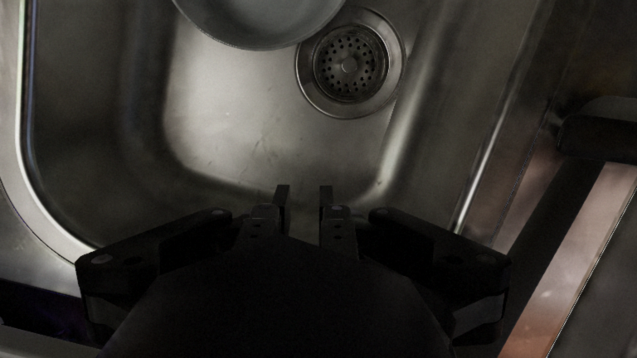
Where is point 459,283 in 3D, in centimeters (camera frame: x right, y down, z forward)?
(4.0, 3.0, 10.8)

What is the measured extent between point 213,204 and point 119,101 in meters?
0.147

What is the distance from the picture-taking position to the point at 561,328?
32.0 cm

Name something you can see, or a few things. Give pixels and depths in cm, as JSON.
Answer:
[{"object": "sink strainer", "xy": [339, 75], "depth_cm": 43.9}]

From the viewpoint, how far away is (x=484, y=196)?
288mm

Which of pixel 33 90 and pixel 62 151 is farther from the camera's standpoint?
pixel 62 151

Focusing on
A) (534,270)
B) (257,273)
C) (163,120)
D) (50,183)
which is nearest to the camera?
(257,273)

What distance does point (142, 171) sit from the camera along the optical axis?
421 mm

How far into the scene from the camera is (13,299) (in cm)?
50.1

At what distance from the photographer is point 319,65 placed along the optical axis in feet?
1.424

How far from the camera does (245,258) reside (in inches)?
2.47

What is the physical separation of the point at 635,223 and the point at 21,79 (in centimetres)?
46.4

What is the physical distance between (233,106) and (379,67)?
0.562 ft

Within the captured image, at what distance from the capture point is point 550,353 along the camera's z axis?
0.326 m

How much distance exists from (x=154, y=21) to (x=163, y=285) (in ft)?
1.317

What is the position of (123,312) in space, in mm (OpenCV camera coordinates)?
(-54, 37, 105)

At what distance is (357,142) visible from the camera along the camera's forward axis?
1.416ft

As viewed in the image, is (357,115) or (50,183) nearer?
(50,183)
